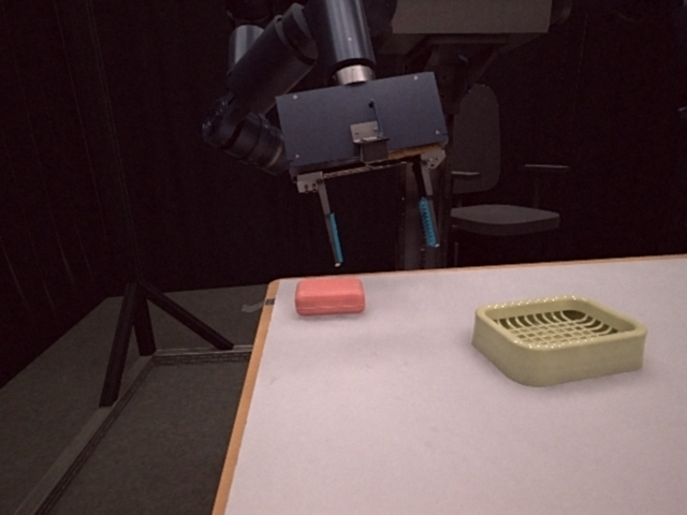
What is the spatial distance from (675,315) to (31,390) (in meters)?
1.858

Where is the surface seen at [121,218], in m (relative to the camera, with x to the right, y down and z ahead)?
(-0.790, -0.140, 1.379)

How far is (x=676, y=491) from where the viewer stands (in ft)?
0.680

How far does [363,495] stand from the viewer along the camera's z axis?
0.211 m

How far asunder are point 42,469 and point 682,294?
147.3 cm

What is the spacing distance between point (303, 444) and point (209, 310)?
6.411ft

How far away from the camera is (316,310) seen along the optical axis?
1.393ft

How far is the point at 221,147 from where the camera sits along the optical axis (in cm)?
62.4

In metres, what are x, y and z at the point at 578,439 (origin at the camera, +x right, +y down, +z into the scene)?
(0.149, 0.115, 0.245)

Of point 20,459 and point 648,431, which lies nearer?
point 648,431

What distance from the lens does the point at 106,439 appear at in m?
1.167

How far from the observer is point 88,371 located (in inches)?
60.19

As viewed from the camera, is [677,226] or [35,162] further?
[35,162]

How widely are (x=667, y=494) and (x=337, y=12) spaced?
17.52 inches

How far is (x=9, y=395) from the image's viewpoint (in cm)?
139.5

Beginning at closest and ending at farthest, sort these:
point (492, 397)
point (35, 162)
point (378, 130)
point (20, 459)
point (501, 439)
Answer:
point (501, 439), point (492, 397), point (378, 130), point (20, 459), point (35, 162)

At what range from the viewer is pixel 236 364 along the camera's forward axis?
1550 millimetres
